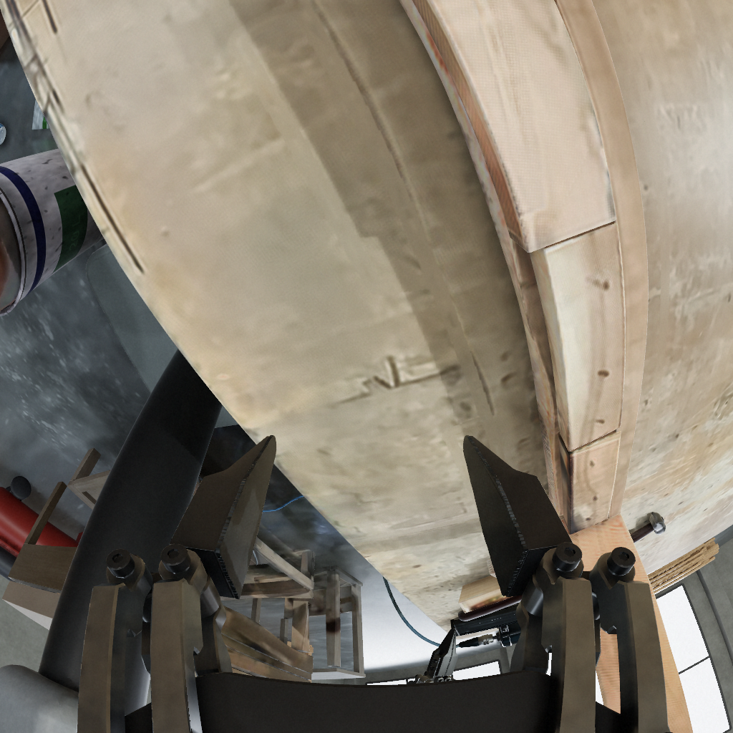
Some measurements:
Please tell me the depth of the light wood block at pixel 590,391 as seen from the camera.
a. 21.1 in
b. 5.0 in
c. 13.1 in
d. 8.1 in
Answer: d.
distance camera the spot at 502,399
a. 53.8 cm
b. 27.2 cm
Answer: b.
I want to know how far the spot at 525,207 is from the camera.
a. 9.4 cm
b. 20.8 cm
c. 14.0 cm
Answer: c.
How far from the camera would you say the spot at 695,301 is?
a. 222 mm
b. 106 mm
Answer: a.
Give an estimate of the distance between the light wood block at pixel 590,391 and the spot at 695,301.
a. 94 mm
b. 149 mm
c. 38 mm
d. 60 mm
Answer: b.
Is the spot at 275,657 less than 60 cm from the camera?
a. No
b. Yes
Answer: a.
